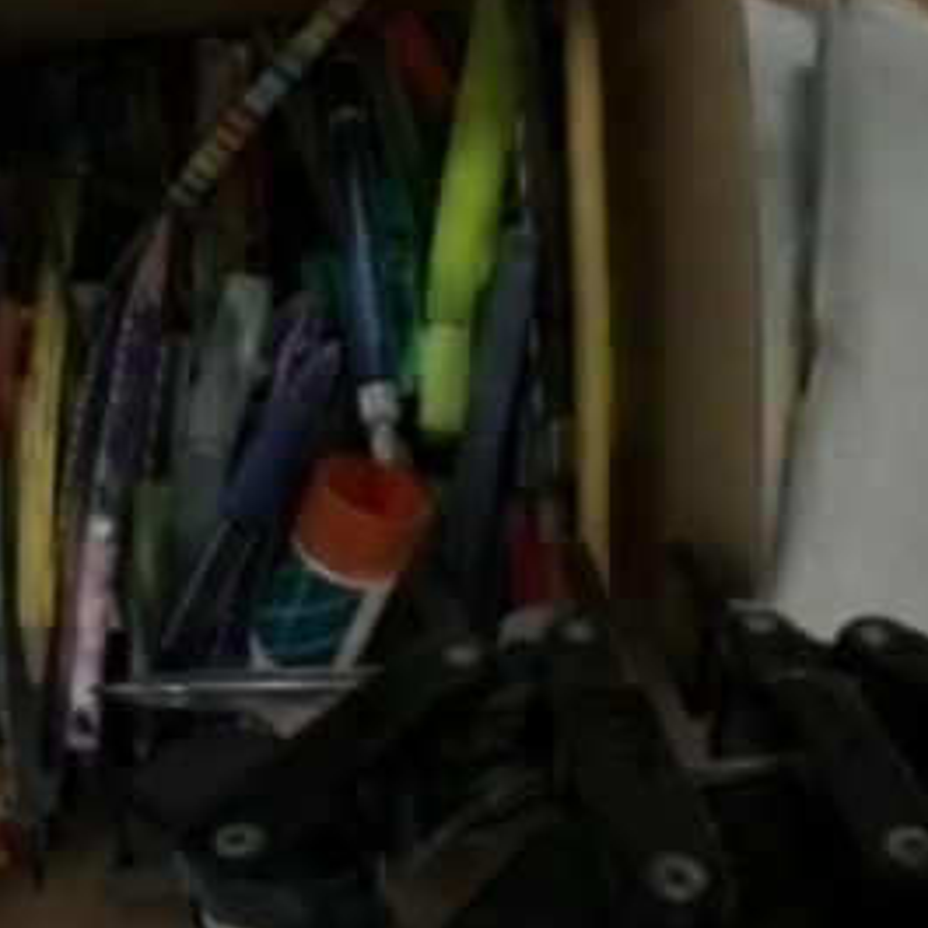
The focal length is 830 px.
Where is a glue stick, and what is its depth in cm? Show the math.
Location: (309, 625)
Edge pixels: (283, 552), (388, 592)
Apparent size = √((388 - 283)² + (592 - 552)²) = 112 px
Real size ≈ 2.5 cm
Depth = focal length × real size / apparent size = 830 × 2.5 / 112 = 18.5 cm
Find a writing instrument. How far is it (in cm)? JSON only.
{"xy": [187, 691], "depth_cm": 17.2}
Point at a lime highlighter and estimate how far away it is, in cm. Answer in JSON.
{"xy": [464, 183], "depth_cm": 17.8}
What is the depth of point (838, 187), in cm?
52.6
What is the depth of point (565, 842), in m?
0.087
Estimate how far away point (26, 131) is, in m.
0.190
